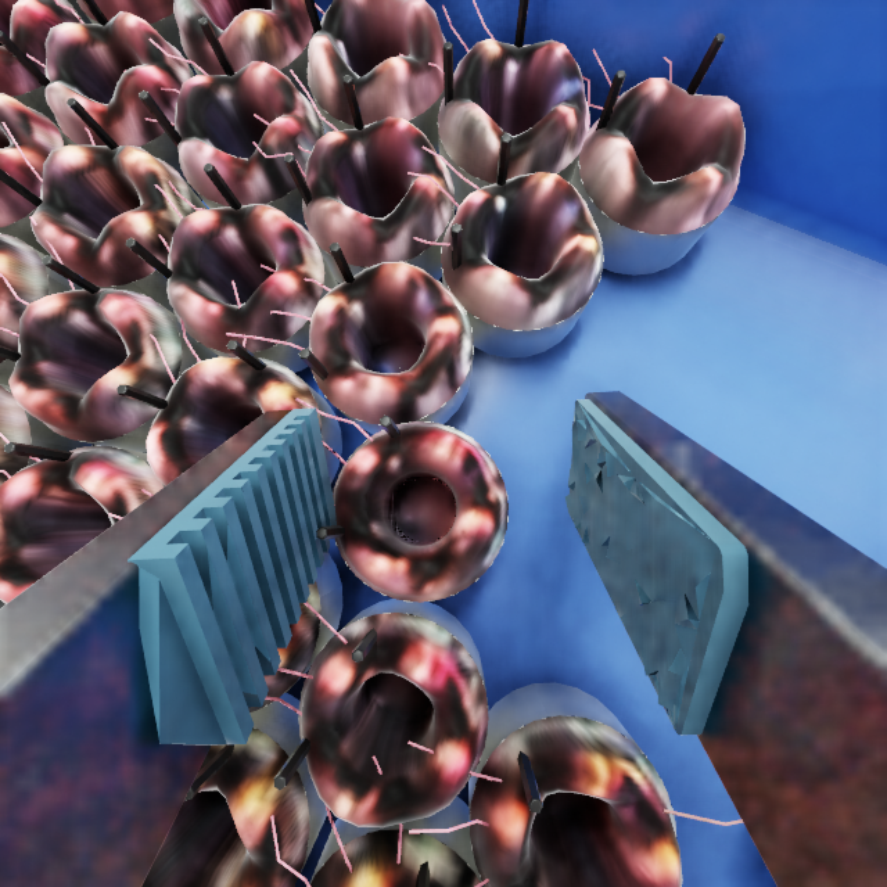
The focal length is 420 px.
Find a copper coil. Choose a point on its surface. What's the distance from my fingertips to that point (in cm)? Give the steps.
Where the fingertips would meet: pixel (444, 465), depth ~ 7.5 cm
Copper coil: pixel (438, 523), depth ~ 9.7 cm
Ahead = object depth - fingertip depth = 9.7 - 7.5 = 2.2 cm
Right of the fingertips ~ -0.1 cm
Down from the fingertips ~ 1.5 cm
Straight-line distance = sqrt(ahead**2 + right**2 + down**2) = sqrt(2.2**2 + (-0.1)**2 + 1.5**2) = 2.7 cm
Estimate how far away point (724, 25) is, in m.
0.08
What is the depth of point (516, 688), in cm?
9.5
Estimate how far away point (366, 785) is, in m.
0.07
